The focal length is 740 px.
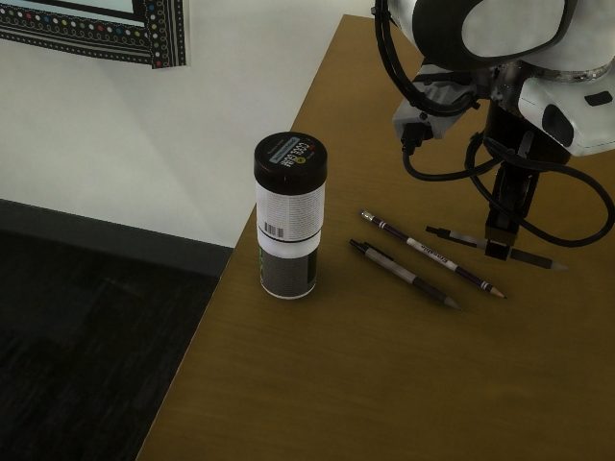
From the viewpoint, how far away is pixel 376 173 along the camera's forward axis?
34.93 inches

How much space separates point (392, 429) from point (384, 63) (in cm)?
31.0

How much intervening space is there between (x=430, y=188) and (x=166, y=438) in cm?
42.7

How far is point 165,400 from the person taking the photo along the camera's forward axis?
2.099 ft

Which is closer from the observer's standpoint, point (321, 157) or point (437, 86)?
point (437, 86)

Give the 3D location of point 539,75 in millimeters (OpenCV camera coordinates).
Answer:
(168, -113, 538)

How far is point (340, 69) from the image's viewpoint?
1065mm

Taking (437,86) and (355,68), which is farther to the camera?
(355,68)

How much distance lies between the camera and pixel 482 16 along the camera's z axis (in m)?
0.464

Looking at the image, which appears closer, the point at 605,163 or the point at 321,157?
the point at 321,157

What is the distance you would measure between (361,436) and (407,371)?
3.24 inches

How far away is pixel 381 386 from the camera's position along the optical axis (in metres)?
0.658

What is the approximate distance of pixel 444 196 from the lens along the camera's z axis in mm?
859

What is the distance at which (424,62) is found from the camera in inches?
24.76

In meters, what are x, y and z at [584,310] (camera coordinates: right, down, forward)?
(0.274, 0.079, 0.733)

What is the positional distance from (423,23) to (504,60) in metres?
0.062

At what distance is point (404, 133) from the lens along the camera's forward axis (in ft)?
1.850
